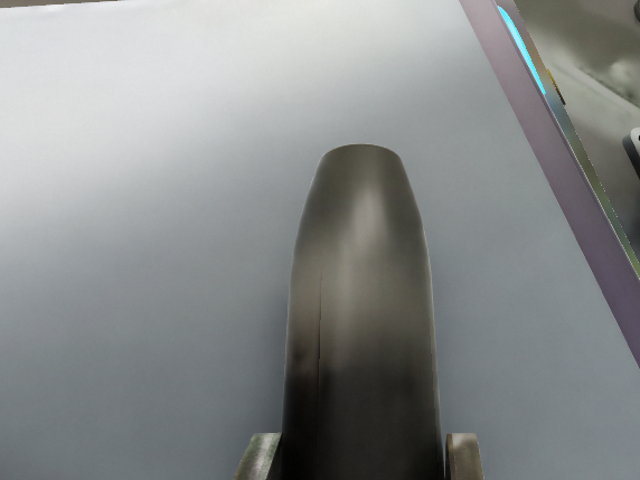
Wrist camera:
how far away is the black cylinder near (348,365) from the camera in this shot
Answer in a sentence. The distance between the lens and the black cylinder near (348,365) is 11.3 cm.
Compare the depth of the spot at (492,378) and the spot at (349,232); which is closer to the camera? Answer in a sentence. When the spot at (492,378) and the spot at (349,232) are compared by distance to the camera, the closer is the spot at (349,232).
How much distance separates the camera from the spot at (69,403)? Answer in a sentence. From the lens, the spot at (69,403) is about 17.1 cm away.
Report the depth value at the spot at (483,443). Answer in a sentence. From the lens, the spot at (483,443) is about 17.3 cm away.
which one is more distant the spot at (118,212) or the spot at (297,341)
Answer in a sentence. Out of the spot at (118,212) and the spot at (297,341), the one further from the camera is the spot at (118,212).
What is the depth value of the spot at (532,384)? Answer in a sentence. Looking through the camera, the spot at (532,384) is about 18.1 cm away.
